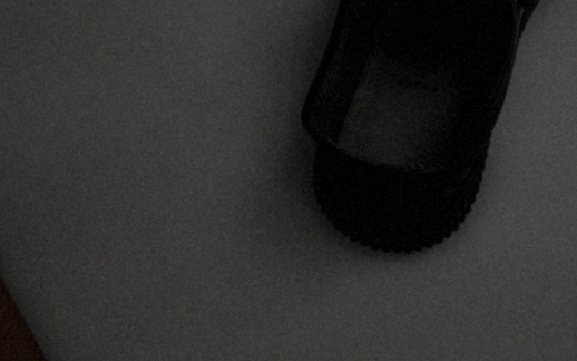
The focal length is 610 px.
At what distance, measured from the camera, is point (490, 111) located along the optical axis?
0.819 feet

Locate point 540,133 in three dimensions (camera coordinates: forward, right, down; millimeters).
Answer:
(307, 130, -24)

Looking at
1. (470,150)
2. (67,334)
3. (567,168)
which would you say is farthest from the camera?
(67,334)

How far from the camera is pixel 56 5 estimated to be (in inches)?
14.63

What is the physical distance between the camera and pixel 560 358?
0.950 ft

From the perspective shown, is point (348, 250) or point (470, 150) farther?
point (348, 250)

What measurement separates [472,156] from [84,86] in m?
0.226

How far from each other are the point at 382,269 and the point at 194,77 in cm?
14.9

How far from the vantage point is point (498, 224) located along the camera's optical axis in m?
0.304

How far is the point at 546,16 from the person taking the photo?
314 mm

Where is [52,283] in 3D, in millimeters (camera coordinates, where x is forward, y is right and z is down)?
(347, -130, 57)

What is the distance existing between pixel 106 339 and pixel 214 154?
0.116 meters

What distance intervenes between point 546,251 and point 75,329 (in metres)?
0.254

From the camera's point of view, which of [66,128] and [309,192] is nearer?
[309,192]

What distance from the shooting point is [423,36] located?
303 millimetres

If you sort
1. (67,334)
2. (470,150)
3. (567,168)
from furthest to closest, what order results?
1. (67,334)
2. (567,168)
3. (470,150)

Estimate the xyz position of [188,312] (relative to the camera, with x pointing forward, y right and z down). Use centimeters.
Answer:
(33.0, -5.3, 7.1)

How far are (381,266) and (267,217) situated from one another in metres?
0.066

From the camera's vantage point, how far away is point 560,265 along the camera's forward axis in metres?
0.296

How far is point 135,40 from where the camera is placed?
0.358 meters

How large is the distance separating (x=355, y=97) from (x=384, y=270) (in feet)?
0.295

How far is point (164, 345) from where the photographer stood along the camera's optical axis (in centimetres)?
33.0
